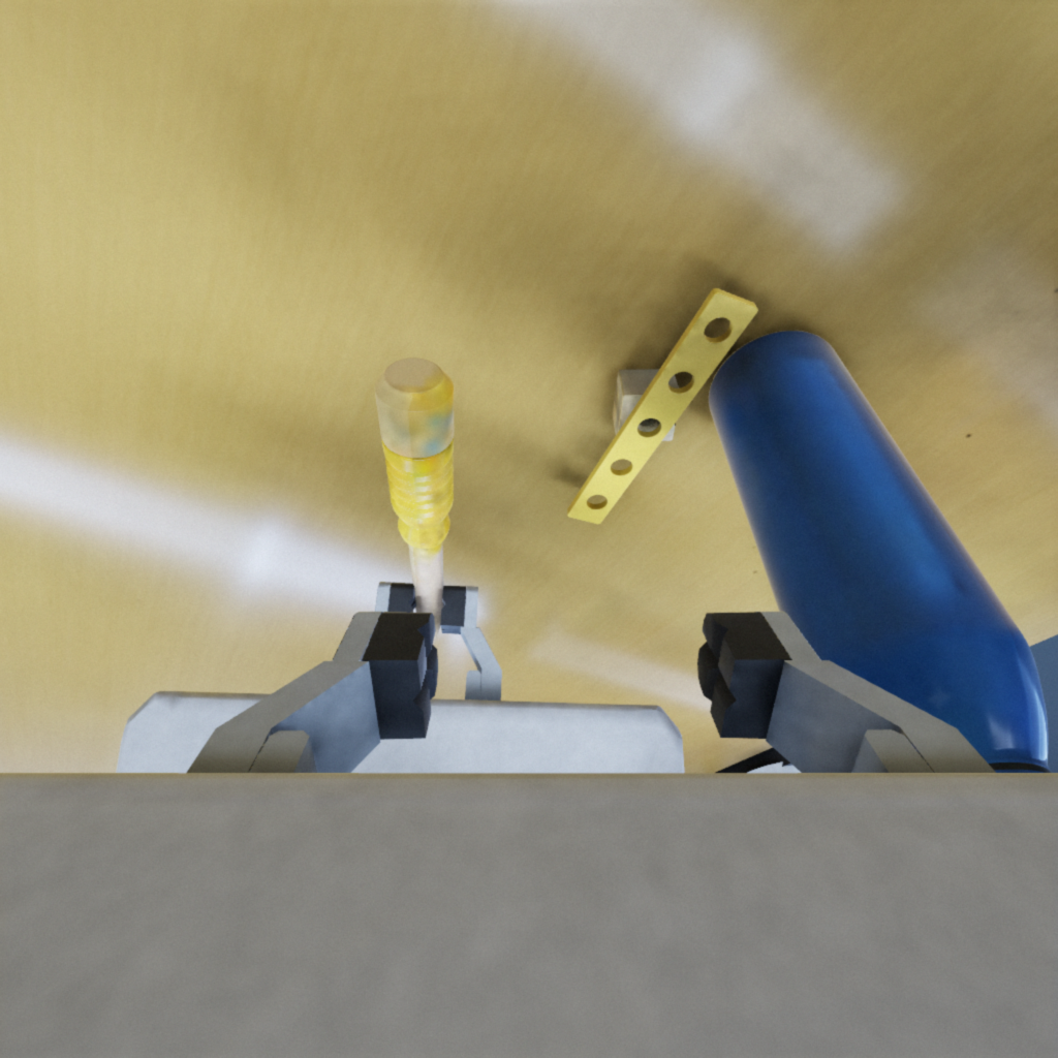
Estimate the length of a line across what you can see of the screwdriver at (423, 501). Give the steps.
Real size ≈ 2.1 cm
Endpoints: (390, 501), (453, 501)
Size in pixels = 453 − 390 = 63 px
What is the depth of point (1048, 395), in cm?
32.5
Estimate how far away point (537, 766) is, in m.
0.21
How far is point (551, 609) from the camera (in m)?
0.48
